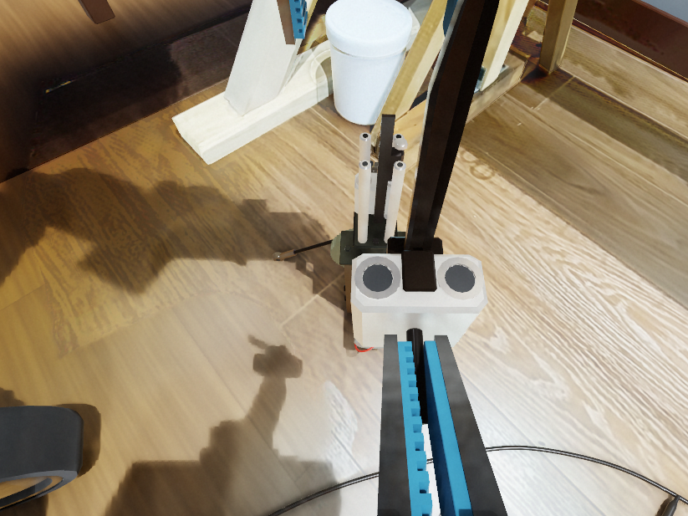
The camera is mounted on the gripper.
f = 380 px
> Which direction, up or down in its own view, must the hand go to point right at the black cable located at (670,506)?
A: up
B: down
B: down
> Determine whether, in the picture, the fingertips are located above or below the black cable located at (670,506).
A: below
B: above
B: above
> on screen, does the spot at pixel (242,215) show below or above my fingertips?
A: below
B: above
B: above
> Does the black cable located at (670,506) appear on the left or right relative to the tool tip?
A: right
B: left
A: right
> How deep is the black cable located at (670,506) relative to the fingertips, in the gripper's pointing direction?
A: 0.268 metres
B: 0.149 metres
B: 0.149 metres
